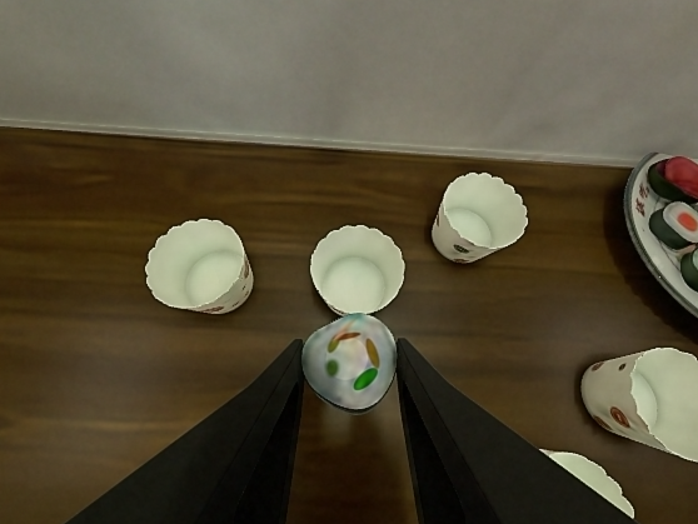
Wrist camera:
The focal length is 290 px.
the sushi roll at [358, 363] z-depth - 103 millimeters
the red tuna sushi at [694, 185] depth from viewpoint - 239 millimeters
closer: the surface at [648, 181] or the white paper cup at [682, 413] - The white paper cup at [682, 413]
